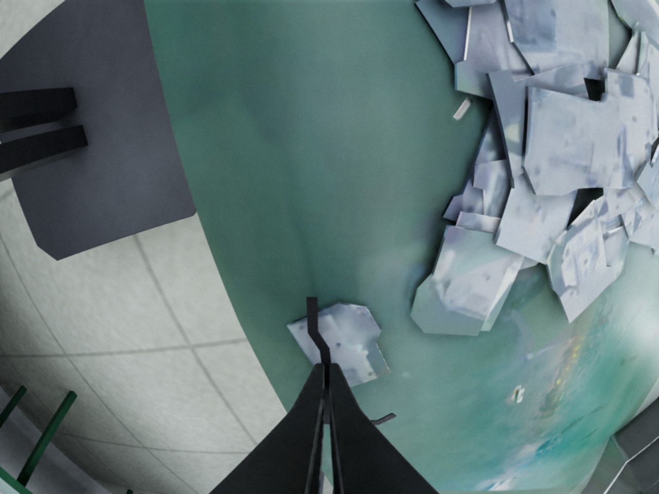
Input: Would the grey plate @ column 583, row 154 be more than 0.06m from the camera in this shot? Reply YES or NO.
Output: YES.
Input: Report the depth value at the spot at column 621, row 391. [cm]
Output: 18.0cm.
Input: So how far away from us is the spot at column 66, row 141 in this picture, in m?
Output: 0.473m.
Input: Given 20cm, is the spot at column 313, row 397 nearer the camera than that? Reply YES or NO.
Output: YES.
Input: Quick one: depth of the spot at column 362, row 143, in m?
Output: 0.104m.
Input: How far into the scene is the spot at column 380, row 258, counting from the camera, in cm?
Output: 12.2cm.
